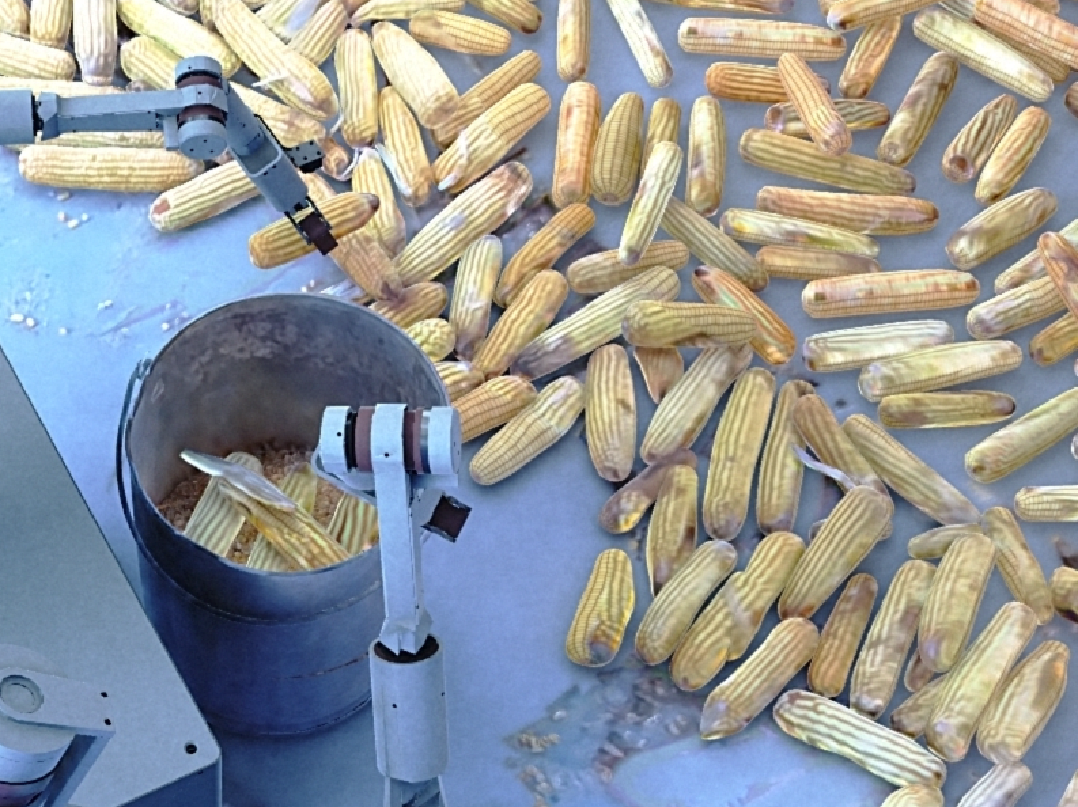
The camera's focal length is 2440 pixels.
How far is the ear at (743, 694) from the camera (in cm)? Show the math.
Real size ≈ 17.1 cm
Edge pixels: (701, 737), (813, 623)
Size in pixels = √((813 − 701)² + (737 − 623)²) = 160 px
Distance = focal length × real size / size in pixels = 2440 × 17.1 / 160 = 260.8 cm
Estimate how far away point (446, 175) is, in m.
2.814
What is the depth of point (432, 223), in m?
2.764
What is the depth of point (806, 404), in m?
2.613
